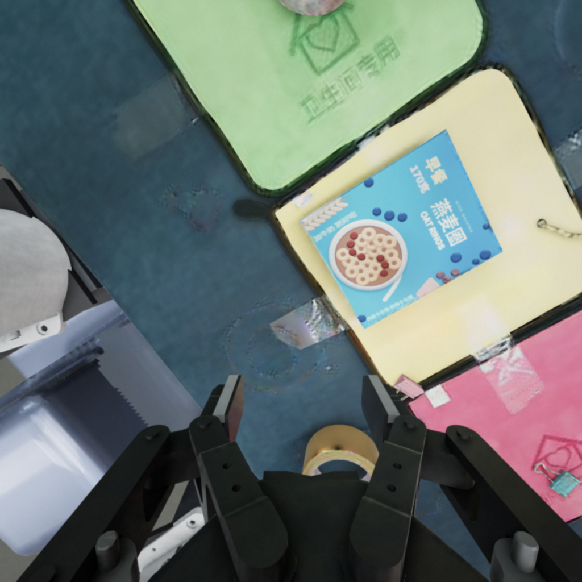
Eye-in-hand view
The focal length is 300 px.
The surface at 150,515 is how far from the camera?
A. 31.6 cm
B. 10.3 cm
C. 18.0 cm
D. 55.5 cm

B

Could you estimate how far the blue food box located at 409,218 is from the camera?
A. 30.6 cm
B. 18.1 cm

A

Which has the larger depth value, the teal binder clip located at 569,481 or the clear tape located at 169,108?
A. the teal binder clip
B. the clear tape

A

